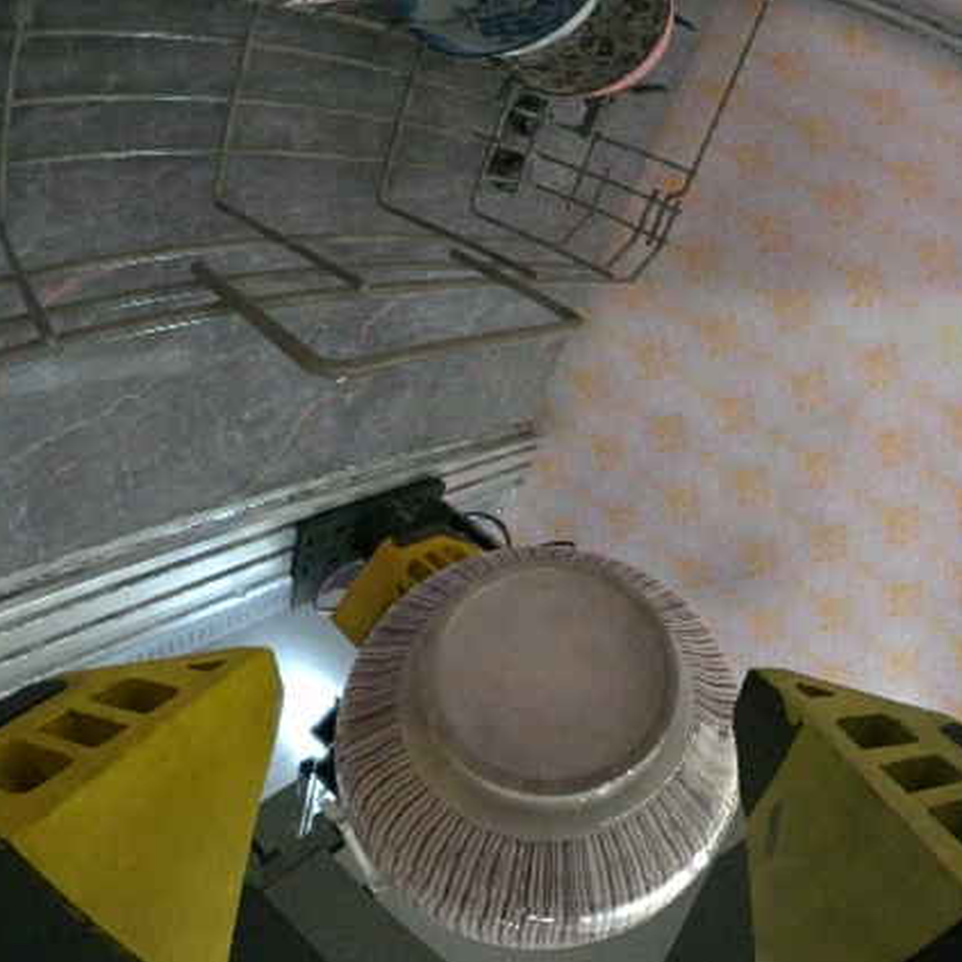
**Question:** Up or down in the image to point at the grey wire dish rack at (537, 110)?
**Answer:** up

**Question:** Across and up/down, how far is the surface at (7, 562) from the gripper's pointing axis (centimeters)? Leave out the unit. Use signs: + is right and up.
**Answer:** -31.9, -8.0

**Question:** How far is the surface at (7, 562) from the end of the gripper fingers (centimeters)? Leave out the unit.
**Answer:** 35.4

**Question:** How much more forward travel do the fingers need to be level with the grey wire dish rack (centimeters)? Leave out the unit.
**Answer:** 37.8

